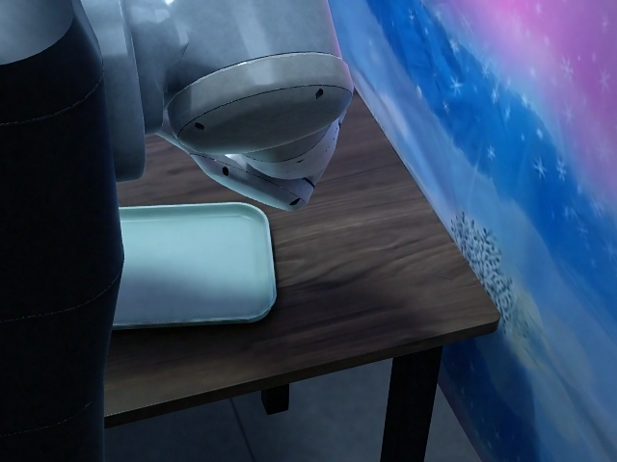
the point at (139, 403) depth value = 104.1 cm
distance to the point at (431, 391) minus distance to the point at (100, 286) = 59.5 cm
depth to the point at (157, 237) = 120.4 cm
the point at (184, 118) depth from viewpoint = 65.9 cm
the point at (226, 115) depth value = 64.6 cm
